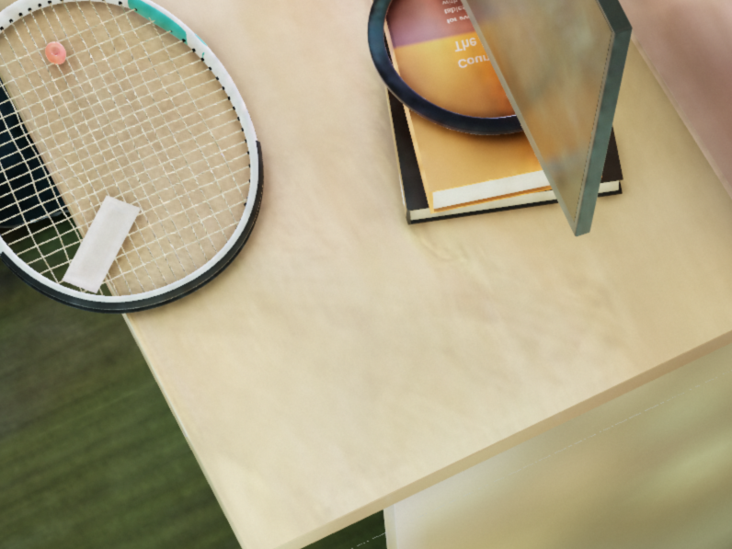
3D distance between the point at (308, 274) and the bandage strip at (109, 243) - 0.19 metres
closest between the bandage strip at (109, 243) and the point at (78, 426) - the bandage strip at (109, 243)
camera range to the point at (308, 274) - 2.93 metres
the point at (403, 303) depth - 2.92 metres
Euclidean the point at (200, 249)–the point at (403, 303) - 0.20 metres
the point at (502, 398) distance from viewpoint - 2.87 metres
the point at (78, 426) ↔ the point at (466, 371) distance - 0.94 metres
